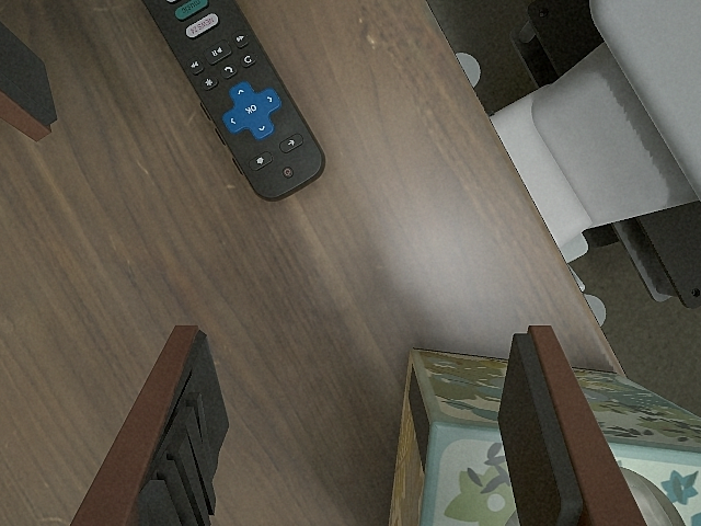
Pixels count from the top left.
Operator: Compute the depth of the black tv remote seen at column 205, row 48 in camera coordinates.
A) 89 mm B) 161 mm C) 289 mm D) 50 mm
Robot: C
Operator: I want to know how far the spot at column 414, row 96 is from the camera.
A) 143 mm B) 304 mm
Robot: B
Operator: Straight-line distance, the black tv remote seen at column 205, row 48 to the spot at column 121, row 505?
A) 252 mm B) 1062 mm C) 517 mm D) 2178 mm
Robot: A
Operator: distance camera the spot at column 441, row 375
A) 139 mm B) 446 mm C) 796 mm D) 249 mm
Robot: D
Operator: For my depth test, please say which of the spot at column 647, row 205 and the spot at column 106, row 81 is the farther object.
A) the spot at column 106, row 81 B) the spot at column 647, row 205
Robot: B
Operator: Camera-to-spot at column 50, row 148 range?
A) 312 mm B) 171 mm
Robot: A
Operator: Looking at this photo, is the spot at column 121, row 505 or the spot at column 349, row 308 farther from where the picture was taken?
A) the spot at column 121, row 505 B) the spot at column 349, row 308
Robot: B
